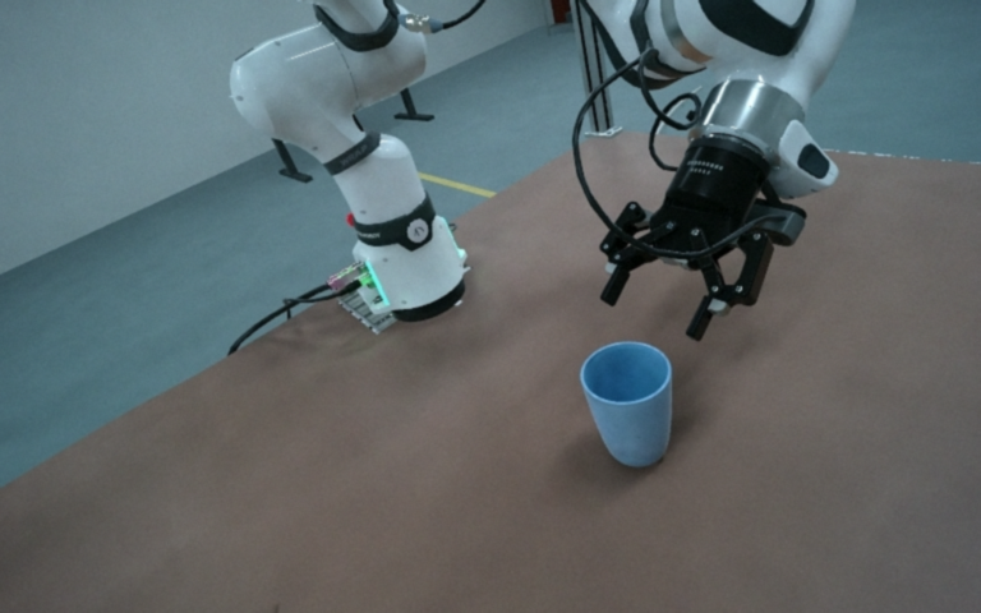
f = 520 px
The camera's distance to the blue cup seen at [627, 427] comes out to 454mm.
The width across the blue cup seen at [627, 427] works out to 71mm.
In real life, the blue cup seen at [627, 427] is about 116mm long.
